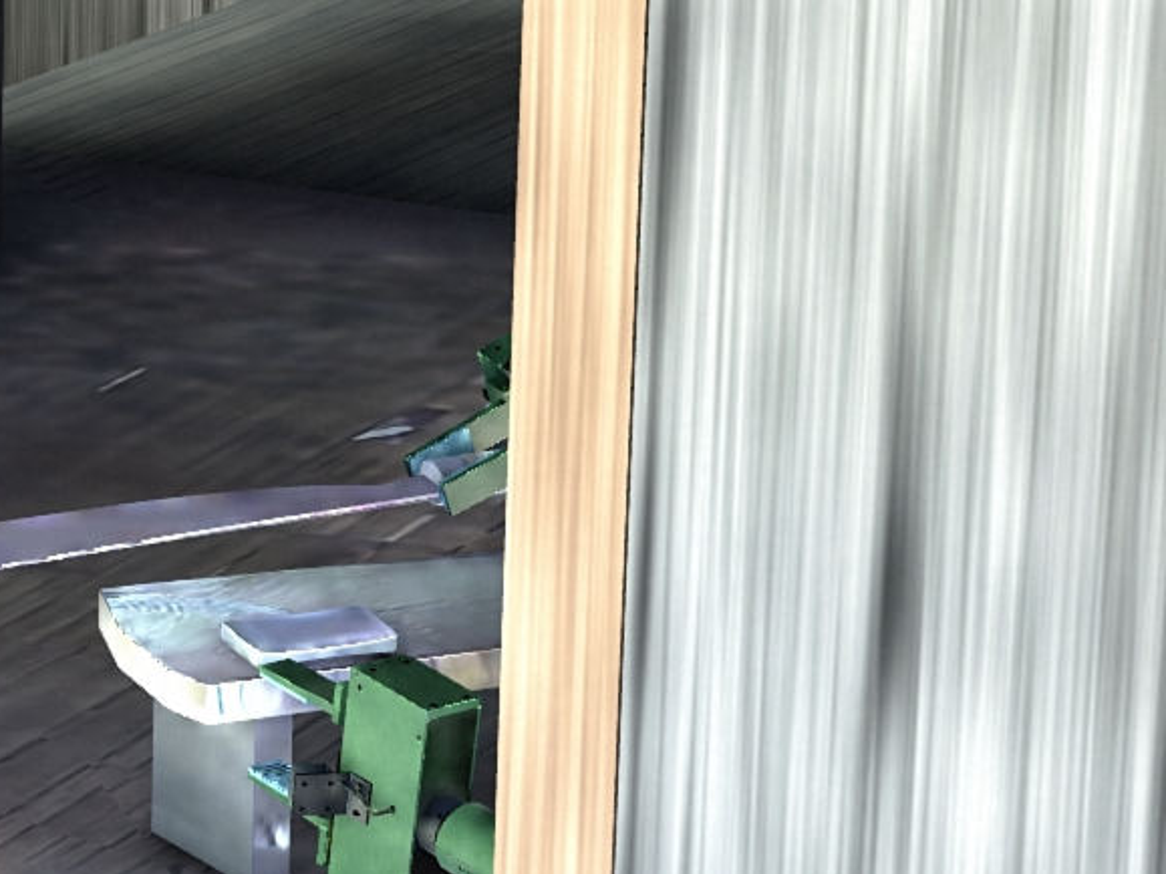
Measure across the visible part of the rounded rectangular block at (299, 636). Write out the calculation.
True size: about 10.3 cm
Edge pixels: (228, 644), (388, 627)
Apparent size = sqrt((388 - 228)^2 + (644 - 627)^2) = 161 px
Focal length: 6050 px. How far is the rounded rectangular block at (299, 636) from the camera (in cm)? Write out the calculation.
Distance from the camera = focal length * true size / apparent size = 6050 * 10.3 / 161 = 387.0 cm
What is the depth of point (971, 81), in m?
3.099
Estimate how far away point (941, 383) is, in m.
3.147
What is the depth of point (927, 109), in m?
3.114
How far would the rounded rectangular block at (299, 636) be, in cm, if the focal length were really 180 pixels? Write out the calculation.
Distance from the camera = focal length * true size / apparent size = 180 * 10.3 / 161 = 11.5 cm
